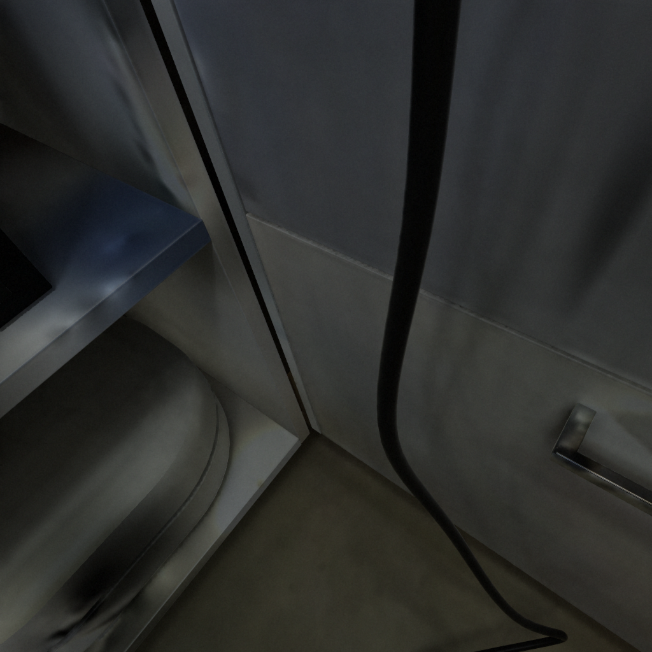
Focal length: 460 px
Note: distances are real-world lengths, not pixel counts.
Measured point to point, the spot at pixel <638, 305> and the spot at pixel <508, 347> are 7.4 cm apart.
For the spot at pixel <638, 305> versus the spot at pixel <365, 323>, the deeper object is the spot at pixel <365, 323>.
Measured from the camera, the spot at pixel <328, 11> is 17.8 cm away.
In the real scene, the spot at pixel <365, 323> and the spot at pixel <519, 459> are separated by 14.6 cm, point to point.
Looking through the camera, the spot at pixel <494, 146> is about 17.4 cm away.
